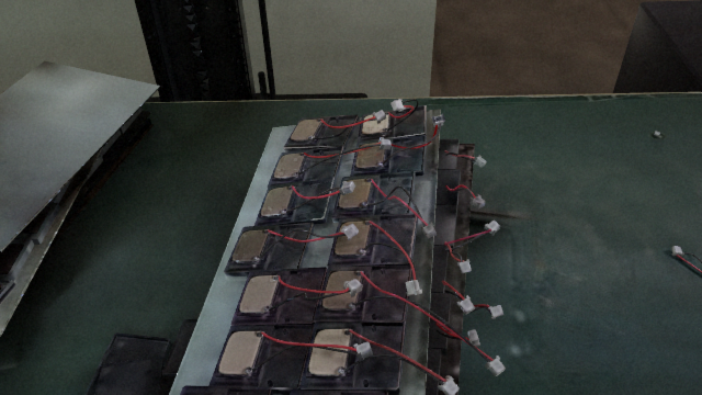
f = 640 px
Depth check: is the flat black module at <391, 288> in front of the spot at <518, 164> from the camera's point of view? Format: JSON
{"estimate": true}
Verify: the spot at <20, 377> has smaller depth from the camera than the spot at <191, 83>. Format: JSON
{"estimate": true}
Would you say the spot at <213, 164> sits under 20 cm away from the camera? Format: JSON
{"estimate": false}
How far into the scene is the spot at <387, 272>, counting from the camera, in centimetres? Format: JSON
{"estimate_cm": 22.3}
Does the spot at <672, 7> appear deeper in the image than the spot at <689, 370>? Format: JSON
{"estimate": true}
What's the 3D distance the flat black module at <391, 288> to the spot at <672, 7>, in centimetres? Format: JSON
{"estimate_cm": 66.7}
